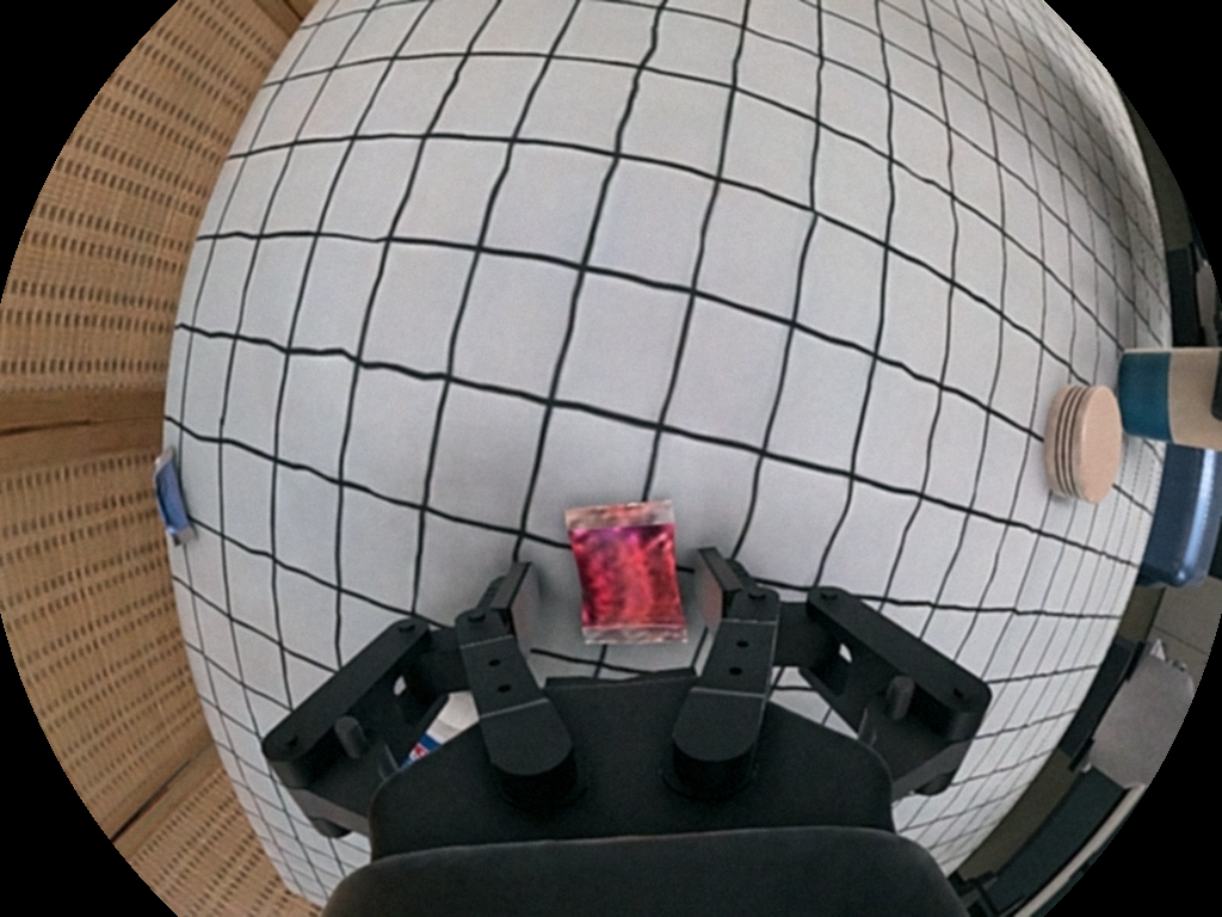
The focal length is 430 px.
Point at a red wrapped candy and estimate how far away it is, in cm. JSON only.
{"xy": [618, 562], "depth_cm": 13.8}
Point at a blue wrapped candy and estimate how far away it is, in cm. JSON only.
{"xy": [164, 485], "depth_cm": 13.6}
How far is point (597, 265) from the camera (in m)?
0.137
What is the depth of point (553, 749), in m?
0.051
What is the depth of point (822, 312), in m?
0.140
